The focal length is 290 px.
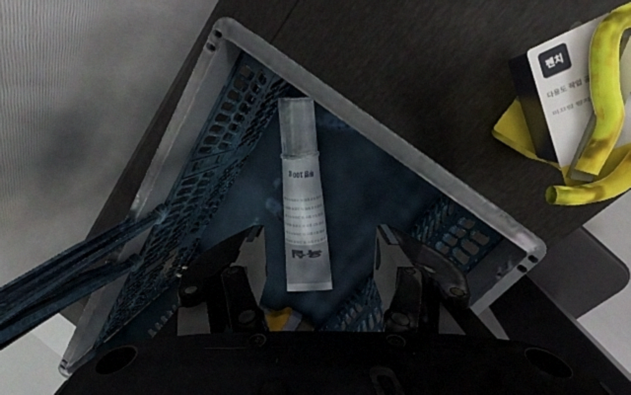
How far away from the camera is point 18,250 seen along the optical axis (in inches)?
11.49

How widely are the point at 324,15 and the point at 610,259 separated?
3.744ft

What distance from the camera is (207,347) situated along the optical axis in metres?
0.050

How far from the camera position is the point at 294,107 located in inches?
9.75

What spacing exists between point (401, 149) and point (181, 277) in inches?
4.29

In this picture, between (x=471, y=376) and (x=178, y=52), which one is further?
(x=178, y=52)

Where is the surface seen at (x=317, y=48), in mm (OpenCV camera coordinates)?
(2, -141, 275)

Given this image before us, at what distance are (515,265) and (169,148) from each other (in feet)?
0.635

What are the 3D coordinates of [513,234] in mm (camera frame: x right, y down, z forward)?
(97, 18, 143)

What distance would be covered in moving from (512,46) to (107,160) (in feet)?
1.329

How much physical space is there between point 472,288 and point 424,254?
7.8cm

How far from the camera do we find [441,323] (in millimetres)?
82

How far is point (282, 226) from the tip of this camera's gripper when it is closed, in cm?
18.4

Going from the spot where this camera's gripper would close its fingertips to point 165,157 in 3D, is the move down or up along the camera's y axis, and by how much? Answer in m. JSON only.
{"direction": "up", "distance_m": 0.048}

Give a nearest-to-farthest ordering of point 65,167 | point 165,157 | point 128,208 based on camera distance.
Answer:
point 165,157 → point 65,167 → point 128,208

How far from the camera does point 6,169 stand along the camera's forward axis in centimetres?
21.7

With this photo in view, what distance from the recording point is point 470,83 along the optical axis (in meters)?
0.262

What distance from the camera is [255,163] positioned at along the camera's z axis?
309 millimetres

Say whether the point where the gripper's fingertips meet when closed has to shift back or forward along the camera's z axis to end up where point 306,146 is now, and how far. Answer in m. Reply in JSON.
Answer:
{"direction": "forward", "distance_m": 0.116}

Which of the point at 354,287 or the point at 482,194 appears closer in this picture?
the point at 482,194

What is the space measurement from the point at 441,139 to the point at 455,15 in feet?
0.345

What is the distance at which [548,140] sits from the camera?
0.202 m

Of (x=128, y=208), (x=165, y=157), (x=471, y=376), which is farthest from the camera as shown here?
(x=128, y=208)

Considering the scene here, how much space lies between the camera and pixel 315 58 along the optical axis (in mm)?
278

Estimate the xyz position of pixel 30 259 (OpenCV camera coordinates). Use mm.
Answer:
(-313, 68, 318)

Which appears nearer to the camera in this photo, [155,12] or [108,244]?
[108,244]

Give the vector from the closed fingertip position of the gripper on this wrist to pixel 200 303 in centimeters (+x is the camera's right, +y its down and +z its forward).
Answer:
(-3.8, 0.7, -5.4)
